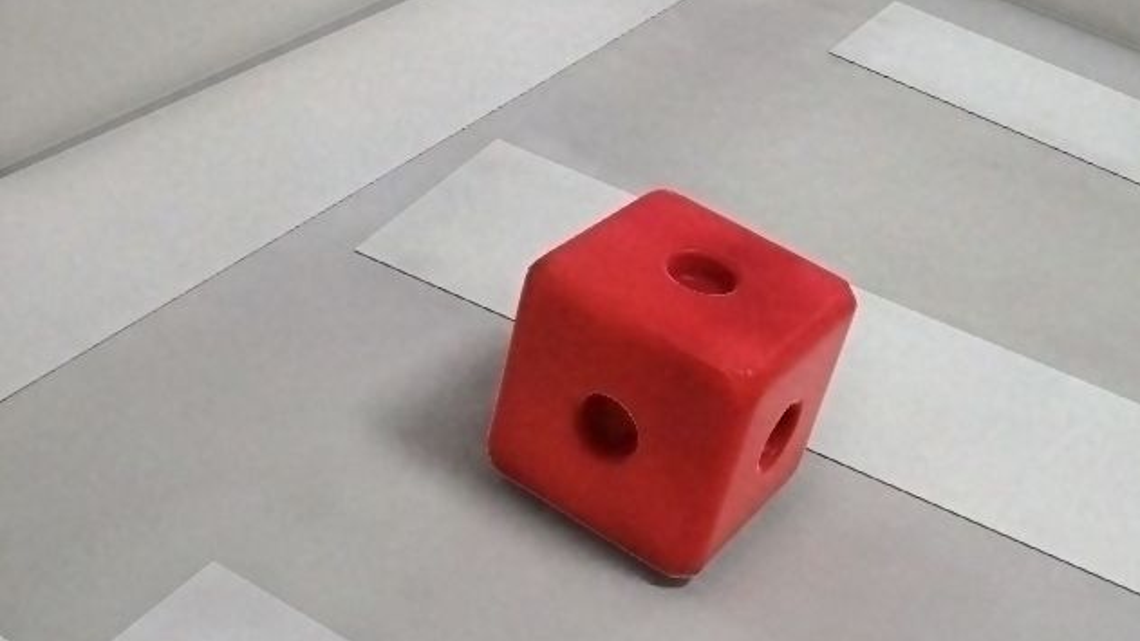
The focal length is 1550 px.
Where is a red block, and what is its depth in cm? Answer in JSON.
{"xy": [732, 349], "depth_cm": 18.2}
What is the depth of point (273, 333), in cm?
21.9
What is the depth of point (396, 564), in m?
0.187
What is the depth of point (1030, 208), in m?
0.312
